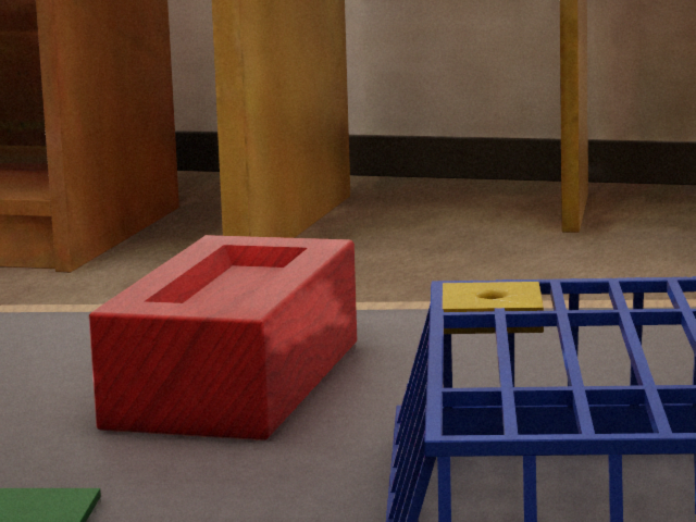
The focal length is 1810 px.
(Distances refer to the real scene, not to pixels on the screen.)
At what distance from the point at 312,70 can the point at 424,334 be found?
1440 millimetres

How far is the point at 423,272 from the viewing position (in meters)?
1.78

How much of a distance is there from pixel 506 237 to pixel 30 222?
1.631ft

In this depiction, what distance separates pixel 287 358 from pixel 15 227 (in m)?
1.27

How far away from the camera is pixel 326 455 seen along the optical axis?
585 millimetres

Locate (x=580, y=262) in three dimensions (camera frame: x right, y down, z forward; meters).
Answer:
(0.232, 0.002, 1.803)

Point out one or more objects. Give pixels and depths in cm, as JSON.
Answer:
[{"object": "red rectangular block", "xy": [216, 325], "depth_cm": 59.3}, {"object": "cage", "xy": [455, 305], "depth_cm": 53.8}]

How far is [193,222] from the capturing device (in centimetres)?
204.0

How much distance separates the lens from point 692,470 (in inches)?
22.10

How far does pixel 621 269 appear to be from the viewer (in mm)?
1773

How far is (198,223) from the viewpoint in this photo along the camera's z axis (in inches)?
80.05

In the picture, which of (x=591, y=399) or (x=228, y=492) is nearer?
(x=591, y=399)

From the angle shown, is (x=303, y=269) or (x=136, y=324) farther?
(x=303, y=269)

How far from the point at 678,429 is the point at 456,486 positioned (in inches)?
3.20

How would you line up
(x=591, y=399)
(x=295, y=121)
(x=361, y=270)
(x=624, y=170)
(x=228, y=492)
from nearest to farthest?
(x=591, y=399) < (x=228, y=492) < (x=361, y=270) < (x=295, y=121) < (x=624, y=170)

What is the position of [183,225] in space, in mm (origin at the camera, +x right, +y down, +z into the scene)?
(-185, -40, 2025)

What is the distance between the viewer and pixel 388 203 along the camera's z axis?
2103 millimetres

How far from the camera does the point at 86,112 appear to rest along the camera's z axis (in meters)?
1.85
